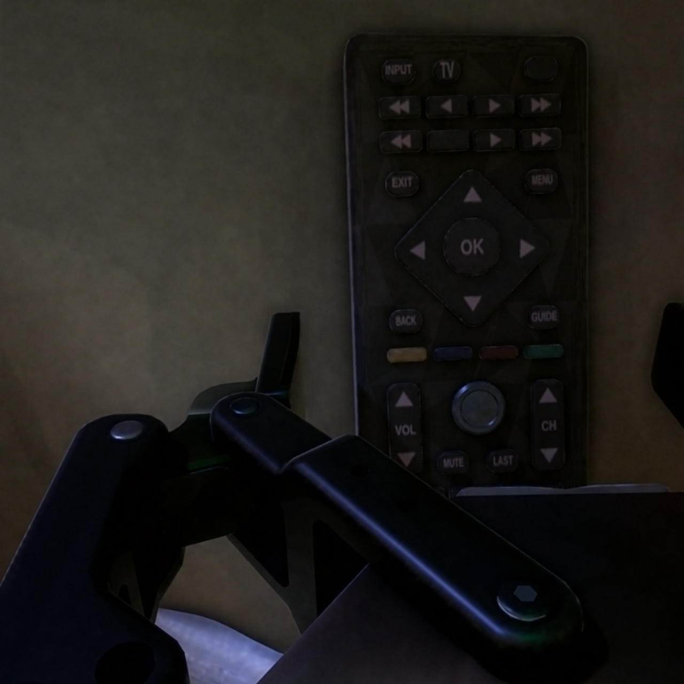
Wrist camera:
The depth of point (x=647, y=176) exceeds that of point (x=177, y=459) by 2.5 inches.
As far as I can tell, point (x=489, y=646) is 2.7 inches from the camera.
Seen from the camera, point (x=282, y=455) lies at a depth of 4.0 inches.
